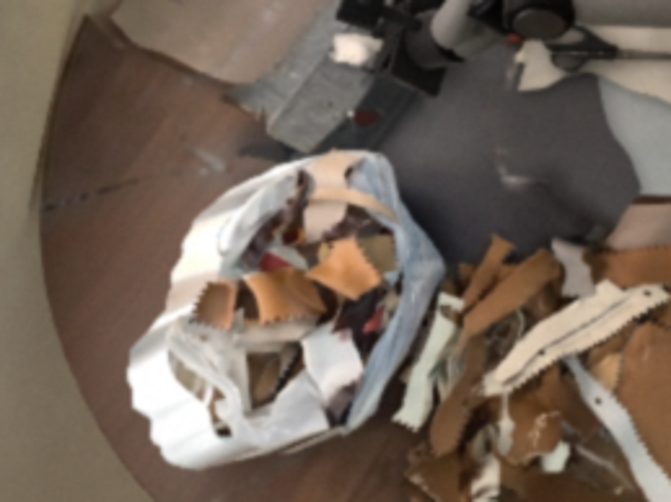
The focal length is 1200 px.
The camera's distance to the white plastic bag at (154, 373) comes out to 1.18m.
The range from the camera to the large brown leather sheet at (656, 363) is 1.23m.
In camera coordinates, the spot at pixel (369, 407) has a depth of 1.20m.
